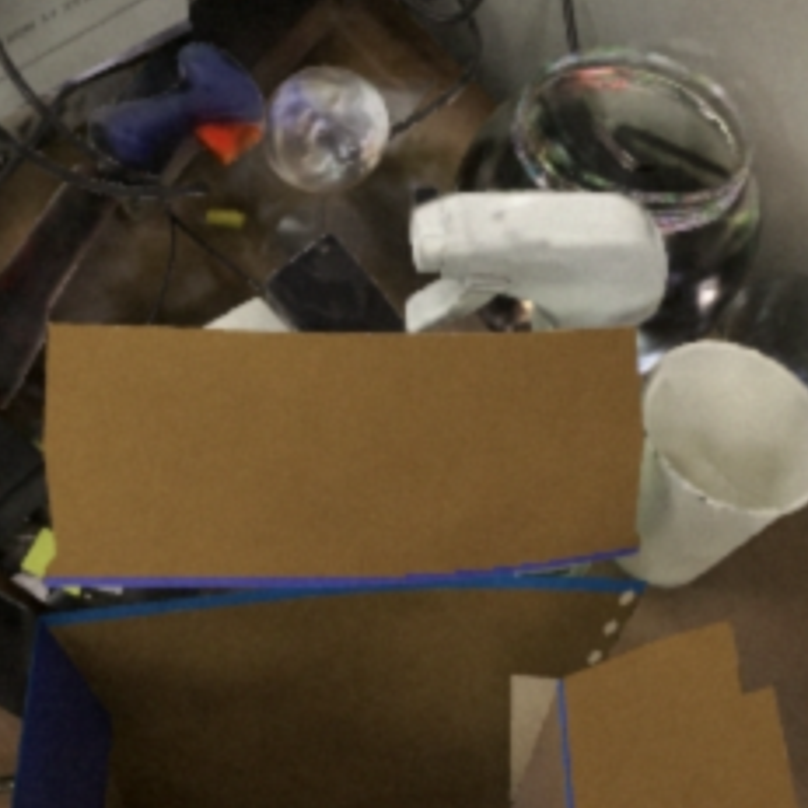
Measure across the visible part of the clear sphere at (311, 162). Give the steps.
Actual size ~ 5.7 cm
Endpoints: (270, 162), (376, 162)
Size in the image = 376 - 270 = 106 px
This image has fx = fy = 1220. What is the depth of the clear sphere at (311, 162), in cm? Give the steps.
Distance = focal length * actual size / size in the image = 1220 * 5.7 / 106 = 65.6 cm
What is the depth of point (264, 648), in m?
0.393
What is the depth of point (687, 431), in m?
0.615
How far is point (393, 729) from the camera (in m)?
0.447
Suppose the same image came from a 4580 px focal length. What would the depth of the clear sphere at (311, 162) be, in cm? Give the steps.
Distance = focal length * actual size / size in the image = 4580 * 5.7 / 106 = 246.3 cm
